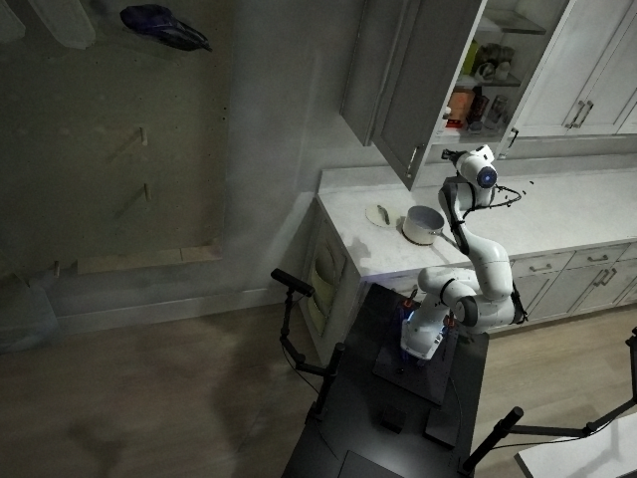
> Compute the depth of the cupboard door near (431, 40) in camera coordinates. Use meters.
1.66 meters
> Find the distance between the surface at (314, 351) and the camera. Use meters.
3.00 meters
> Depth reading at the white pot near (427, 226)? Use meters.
2.58 meters
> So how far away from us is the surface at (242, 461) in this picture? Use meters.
2.43 meters
